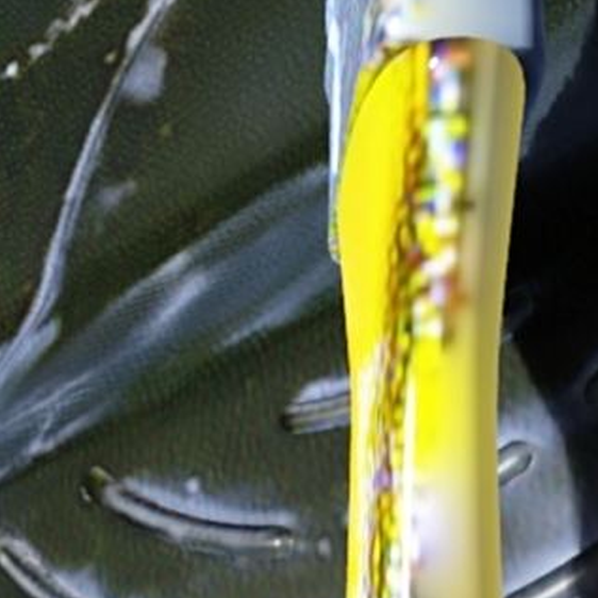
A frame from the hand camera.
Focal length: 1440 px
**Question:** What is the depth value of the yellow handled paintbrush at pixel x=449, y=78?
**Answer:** 0.089 meters.

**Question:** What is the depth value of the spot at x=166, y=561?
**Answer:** 0.157 meters.

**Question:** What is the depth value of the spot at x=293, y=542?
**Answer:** 0.147 meters.

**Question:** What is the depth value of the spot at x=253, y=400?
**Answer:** 0.157 meters.

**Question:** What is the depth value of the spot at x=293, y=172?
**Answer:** 0.190 meters.

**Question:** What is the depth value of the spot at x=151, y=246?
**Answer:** 0.202 meters.

